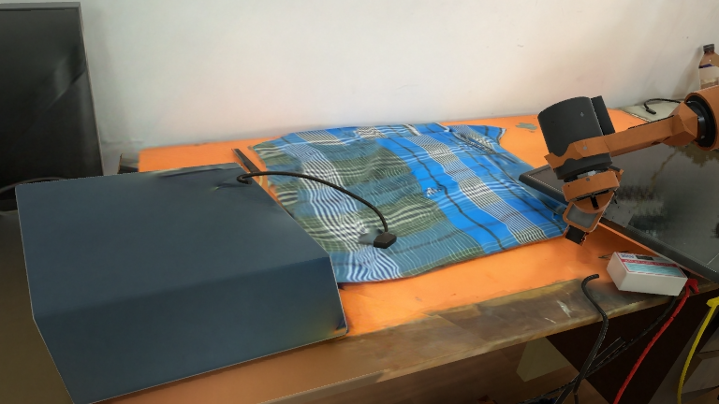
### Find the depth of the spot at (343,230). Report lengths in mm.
768 mm

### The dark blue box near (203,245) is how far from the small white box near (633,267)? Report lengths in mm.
606 mm

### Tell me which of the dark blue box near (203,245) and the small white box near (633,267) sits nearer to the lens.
the dark blue box

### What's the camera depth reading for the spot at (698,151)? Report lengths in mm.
1044 mm

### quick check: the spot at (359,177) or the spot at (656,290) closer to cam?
the spot at (656,290)

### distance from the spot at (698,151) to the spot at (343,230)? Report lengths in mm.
844 mm

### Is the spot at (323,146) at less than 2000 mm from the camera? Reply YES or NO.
YES

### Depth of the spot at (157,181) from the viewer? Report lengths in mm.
670 mm

